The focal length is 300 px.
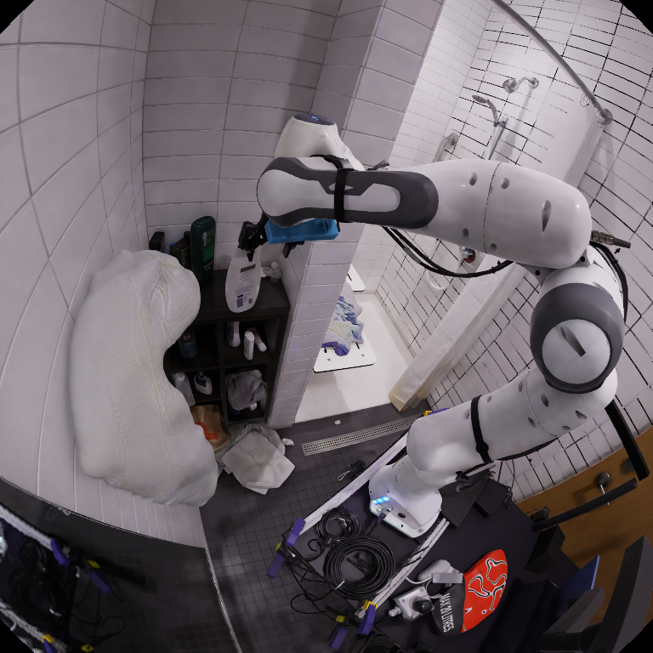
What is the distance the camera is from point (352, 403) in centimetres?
182.7

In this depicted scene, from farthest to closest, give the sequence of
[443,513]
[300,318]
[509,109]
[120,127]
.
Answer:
[509,109] > [300,318] > [443,513] > [120,127]

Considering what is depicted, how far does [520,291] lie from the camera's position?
49.43 inches

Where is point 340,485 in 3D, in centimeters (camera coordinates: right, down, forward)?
(7.5, 85.0, 145.7)

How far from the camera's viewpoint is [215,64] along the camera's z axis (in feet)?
1.655

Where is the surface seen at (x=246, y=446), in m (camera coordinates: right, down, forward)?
(-0.411, 0.615, 1.424)

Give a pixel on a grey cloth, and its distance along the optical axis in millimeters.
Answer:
[250, 386], 1248 millimeters

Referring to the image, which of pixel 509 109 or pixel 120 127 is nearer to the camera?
pixel 120 127

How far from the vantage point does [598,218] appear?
81.9 cm

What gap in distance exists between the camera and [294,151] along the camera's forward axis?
417mm

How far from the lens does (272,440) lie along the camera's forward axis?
1498 millimetres

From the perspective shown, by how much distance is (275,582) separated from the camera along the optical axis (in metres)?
1.037

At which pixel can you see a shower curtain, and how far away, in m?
(467,309), 1.297 m

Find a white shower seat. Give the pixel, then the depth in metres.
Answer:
(362,359), 1.460 metres

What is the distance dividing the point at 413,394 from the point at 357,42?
1723 millimetres

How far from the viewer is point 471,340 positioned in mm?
1555

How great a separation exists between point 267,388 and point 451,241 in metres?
1.133

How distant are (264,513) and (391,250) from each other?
1.928 metres

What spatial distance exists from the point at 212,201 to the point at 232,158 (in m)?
0.147

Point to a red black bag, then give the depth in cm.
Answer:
[470, 605], 47.9 cm

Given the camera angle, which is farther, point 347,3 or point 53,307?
point 347,3

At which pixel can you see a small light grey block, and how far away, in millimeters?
(440, 577), 529 millimeters

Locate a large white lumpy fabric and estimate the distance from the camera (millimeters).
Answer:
(129, 443), 280 millimeters
